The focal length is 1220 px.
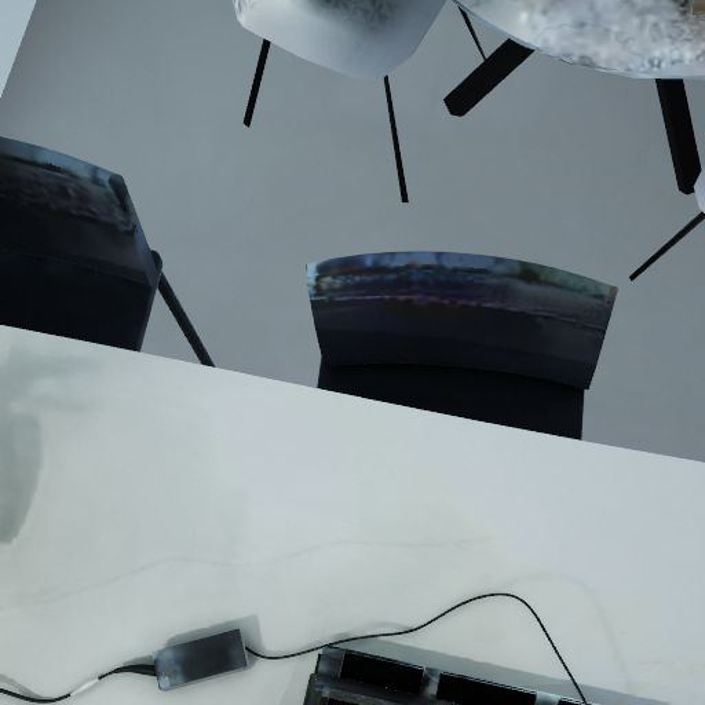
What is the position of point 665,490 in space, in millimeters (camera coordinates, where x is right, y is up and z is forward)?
(397, -175, 1543)

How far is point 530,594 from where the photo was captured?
1.508 metres

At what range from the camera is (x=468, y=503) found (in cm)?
155.2

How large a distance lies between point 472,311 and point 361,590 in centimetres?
43.8

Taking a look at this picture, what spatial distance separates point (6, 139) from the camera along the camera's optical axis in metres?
1.716

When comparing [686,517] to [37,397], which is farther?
[37,397]

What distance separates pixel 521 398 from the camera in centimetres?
185.8

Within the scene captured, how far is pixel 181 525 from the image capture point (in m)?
1.563

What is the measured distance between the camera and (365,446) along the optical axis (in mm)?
1586

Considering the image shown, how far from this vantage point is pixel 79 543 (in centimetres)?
156.3

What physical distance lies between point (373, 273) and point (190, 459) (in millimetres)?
349

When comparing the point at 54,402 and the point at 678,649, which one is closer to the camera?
the point at 678,649

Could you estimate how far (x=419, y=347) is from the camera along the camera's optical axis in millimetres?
1834

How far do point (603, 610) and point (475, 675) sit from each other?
17.7 cm

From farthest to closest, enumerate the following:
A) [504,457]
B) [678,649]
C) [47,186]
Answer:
[47,186]
[504,457]
[678,649]

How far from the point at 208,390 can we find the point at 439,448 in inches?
12.50

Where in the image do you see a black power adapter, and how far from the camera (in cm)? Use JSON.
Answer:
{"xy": [215, 658], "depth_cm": 147.0}

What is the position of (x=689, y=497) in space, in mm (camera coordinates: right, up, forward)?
(425, -184, 1538)
